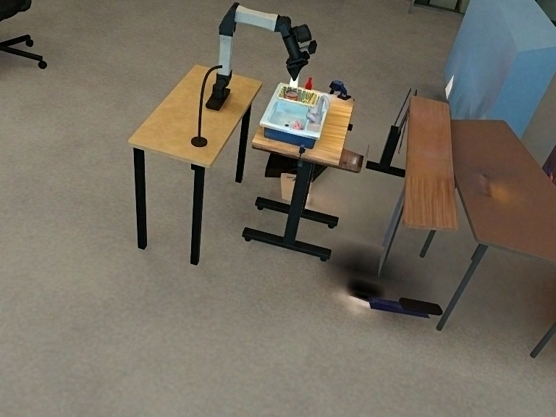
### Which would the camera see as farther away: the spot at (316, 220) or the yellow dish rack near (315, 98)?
The spot at (316, 220).

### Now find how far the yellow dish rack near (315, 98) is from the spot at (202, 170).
0.69 m.

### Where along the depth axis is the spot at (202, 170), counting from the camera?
2.34 m.

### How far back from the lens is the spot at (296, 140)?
2.40 m.

